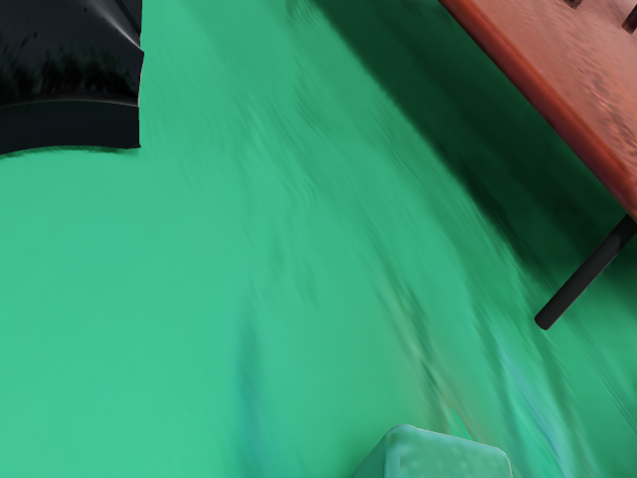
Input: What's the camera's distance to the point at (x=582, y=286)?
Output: 13.4 in
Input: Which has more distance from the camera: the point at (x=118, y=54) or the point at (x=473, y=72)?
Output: The point at (x=473, y=72)
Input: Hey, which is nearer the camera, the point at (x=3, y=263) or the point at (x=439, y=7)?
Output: The point at (x=3, y=263)
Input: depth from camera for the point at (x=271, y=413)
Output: 9.9 in
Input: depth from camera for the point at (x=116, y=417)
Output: 8.9 in
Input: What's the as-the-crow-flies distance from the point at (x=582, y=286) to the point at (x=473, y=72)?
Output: 10.0 in
